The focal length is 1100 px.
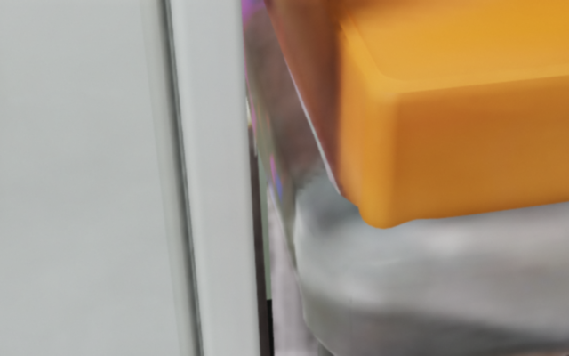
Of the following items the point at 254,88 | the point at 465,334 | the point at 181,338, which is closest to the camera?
the point at 465,334

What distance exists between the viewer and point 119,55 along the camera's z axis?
0.335 meters

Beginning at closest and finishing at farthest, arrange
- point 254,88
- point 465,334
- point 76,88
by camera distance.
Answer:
point 76,88 → point 465,334 → point 254,88

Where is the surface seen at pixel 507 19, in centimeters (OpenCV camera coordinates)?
(7.4, -5.3, 36.6)

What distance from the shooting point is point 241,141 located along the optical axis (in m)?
0.359

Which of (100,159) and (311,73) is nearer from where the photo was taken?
(100,159)

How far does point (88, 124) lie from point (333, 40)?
0.291ft

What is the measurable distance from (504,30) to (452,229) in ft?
0.221

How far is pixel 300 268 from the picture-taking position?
14.97 inches

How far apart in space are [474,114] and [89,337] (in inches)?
6.37

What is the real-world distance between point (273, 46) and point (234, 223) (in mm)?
111

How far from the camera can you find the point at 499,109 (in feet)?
1.113

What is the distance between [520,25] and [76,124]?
14.9cm

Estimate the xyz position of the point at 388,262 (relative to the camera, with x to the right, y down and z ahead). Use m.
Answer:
(0.034, 0.027, 0.352)

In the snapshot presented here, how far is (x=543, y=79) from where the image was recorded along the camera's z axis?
33.7 centimetres

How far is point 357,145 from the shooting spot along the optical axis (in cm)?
35.5

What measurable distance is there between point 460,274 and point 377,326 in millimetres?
33

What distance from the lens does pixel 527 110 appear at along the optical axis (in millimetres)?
341

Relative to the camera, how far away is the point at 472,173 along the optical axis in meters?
0.351

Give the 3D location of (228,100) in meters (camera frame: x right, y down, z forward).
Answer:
(-0.018, -0.025, 0.349)

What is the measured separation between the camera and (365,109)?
339 mm

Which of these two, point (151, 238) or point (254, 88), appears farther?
point (254, 88)

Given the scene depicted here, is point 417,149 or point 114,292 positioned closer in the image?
point 417,149
